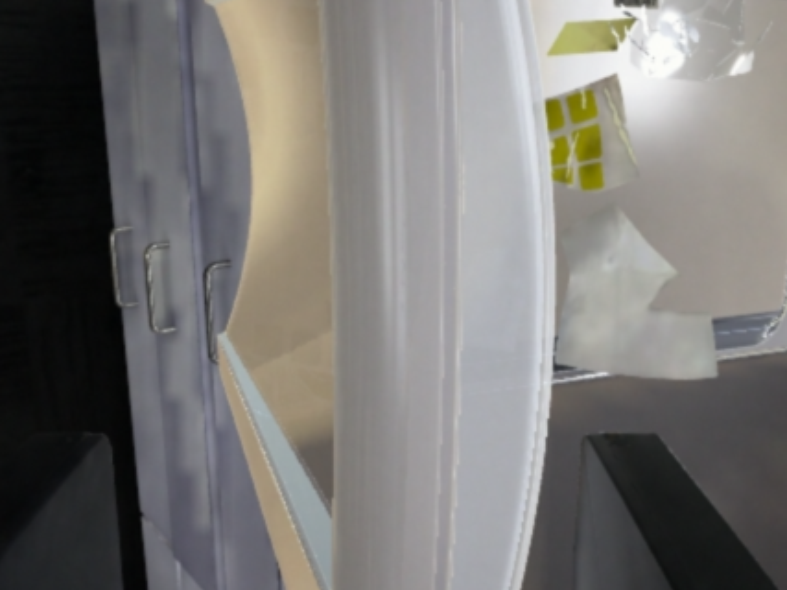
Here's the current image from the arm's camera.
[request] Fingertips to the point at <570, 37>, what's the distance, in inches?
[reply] 13.9 in
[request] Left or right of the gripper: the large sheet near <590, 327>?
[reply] Right
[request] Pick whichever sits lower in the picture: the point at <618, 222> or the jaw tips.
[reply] The jaw tips
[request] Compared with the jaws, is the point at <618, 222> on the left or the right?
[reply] Right
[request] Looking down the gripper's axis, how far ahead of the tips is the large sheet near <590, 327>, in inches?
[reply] 13.4 in
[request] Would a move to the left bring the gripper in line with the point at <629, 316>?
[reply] Nope
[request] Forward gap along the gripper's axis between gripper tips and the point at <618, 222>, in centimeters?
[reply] 34.7 cm
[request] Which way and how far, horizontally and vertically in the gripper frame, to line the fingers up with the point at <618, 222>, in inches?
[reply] Right 5.0 in / down 1.0 in
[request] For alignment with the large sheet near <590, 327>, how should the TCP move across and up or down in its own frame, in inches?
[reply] Right 4.4 in / down 3.3 in
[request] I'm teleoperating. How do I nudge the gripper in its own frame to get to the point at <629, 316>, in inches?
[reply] Right 5.4 in / down 3.1 in / forward 13.8 in
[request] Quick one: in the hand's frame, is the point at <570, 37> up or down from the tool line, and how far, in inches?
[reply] Up 2.7 in
